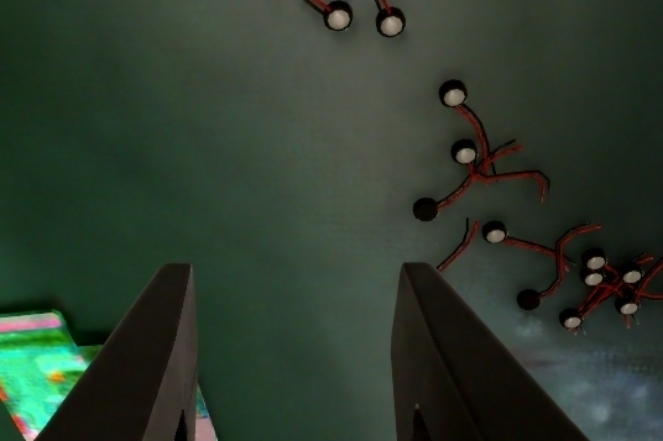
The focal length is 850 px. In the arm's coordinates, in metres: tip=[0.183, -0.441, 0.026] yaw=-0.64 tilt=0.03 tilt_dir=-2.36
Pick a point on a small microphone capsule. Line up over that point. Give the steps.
Small microphone capsule: at (343, 12)
Where the gripper would land: (289, 92)
Error right in the image ≈ 0.007 m
Error up in the image ≈ 0.014 m
Image right, in the arm's axes = (cos(yaw), sin(yaw)) = (cos(-0.64), sin(-0.64)) = (0.802, -0.597)
Image up, in the arm's axes = (-sin(yaw), cos(yaw)) = (0.597, 0.802)
Move = error right × image right + error up × image up = 0.007 × (0.802, -0.597) + 0.014 × (0.597, 0.802) = (0.014, 0.007) m
Target = tip + move = (0.183, -0.441) + (0.014, 0.007) = (0.197, -0.434) m
Length of the move = √(0.014² + 0.007²) = 0.016 m
Lined up before moving (within 0.02 m)? 0.016 < 0.02, so yes
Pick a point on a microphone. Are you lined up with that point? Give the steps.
Microphone: at (628, 273)
Where the gripper would land: (289, 92)
Error right in the image ≈ 0.058 m
Error up in the image ≈ -0.036 m
Image right, in the arm's axes = (cos(yaw), sin(yaw)) = (cos(-0.64), sin(-0.64)) = (0.802, -0.597)
Image up, in the arm's axes = (-sin(yaw), cos(yaw)) = (0.597, 0.802)
Move = error right × image right + error up × image up = 0.058 × (0.802, -0.597) + (-0.036) × (0.597, 0.802) = (0.025, -0.063) m
Target = tip + move = (0.183, -0.441) + (0.025, -0.063) = (0.208, -0.504) m
Length of the move = √(0.025² + (-0.063)²) = 0.068 m
Lined up (within 0.02 m)? 0.068 ≥ 0.02, so no
